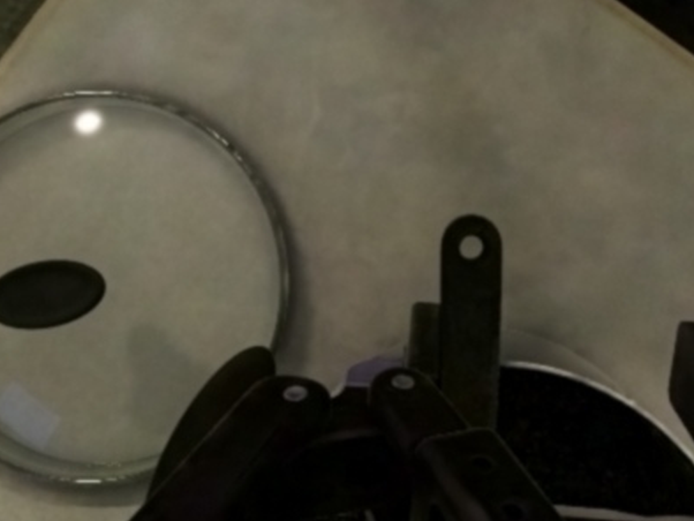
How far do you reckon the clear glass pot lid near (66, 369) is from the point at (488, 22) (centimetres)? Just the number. 32.0
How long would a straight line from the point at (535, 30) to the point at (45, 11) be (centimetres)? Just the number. 31.1
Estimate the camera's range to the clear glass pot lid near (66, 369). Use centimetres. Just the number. 39.5
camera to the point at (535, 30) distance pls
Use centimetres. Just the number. 37.7
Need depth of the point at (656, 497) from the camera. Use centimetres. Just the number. 37.6
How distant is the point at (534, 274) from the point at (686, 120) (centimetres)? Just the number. 13.3
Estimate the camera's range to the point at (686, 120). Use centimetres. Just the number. 36.8
